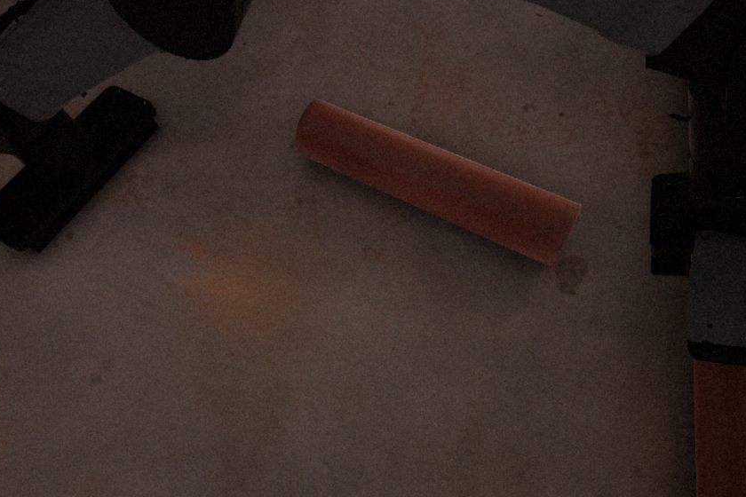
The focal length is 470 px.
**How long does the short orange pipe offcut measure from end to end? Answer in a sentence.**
Measured end to end, the short orange pipe offcut is approximately 25.7 centimeters.

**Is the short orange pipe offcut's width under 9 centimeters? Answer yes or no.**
yes

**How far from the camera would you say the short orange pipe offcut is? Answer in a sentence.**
From the look of it, the short orange pipe offcut is 39.0 centimeters from the camera.

